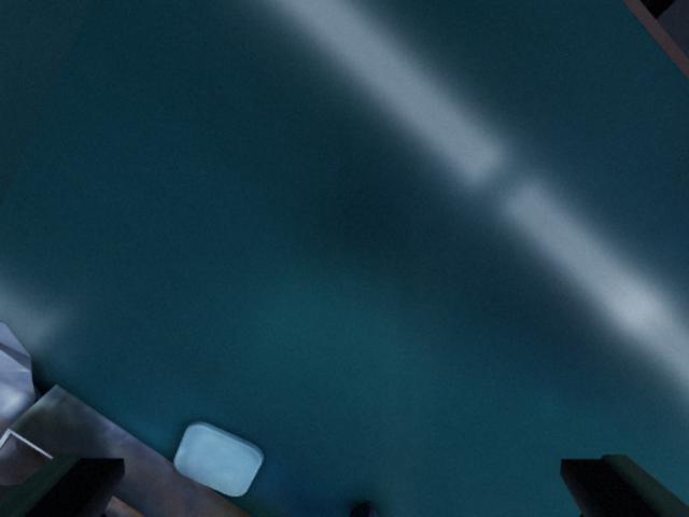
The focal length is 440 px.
Q1. nearer the camera? the point at 59,472 or the pale blue cap at pixel 216,466
A1. the point at 59,472

Q2. nearer the camera? the point at 587,134 or the point at 338,253
A2. the point at 587,134

Q3. nearer the camera? the point at 155,167 or the point at 296,49
A3. the point at 296,49

Q4. nearer the camera? the point at 666,285 or the point at 538,497
A4. the point at 666,285

Q5. Work out how far the point at 538,497 is from the pale blue cap at pixel 216,466.
A5. 0.246 meters

Q6. Estimate the true distance between the point at 155,167 and the point at 587,134.
A6. 0.233 meters

